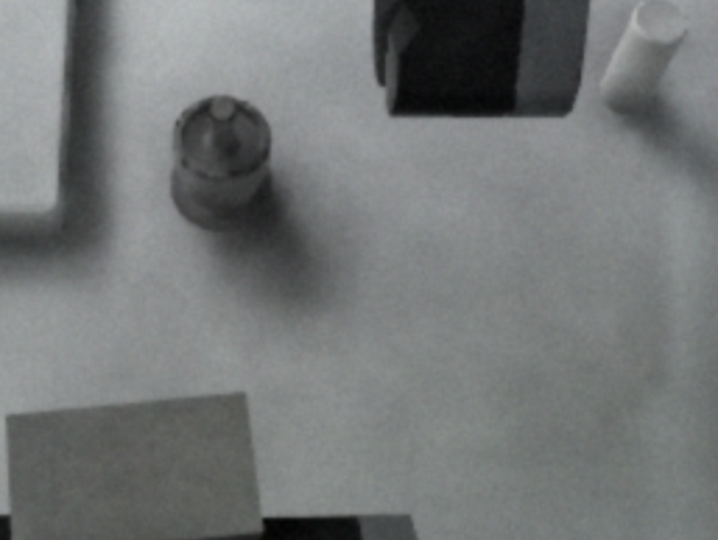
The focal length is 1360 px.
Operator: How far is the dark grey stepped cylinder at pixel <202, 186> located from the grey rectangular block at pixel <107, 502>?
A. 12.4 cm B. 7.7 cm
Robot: B
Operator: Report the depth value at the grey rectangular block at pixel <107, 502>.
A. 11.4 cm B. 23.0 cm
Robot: A
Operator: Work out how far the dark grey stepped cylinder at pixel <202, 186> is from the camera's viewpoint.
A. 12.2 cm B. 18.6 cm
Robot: B
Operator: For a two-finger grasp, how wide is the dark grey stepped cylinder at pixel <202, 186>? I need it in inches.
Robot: 0.5 in
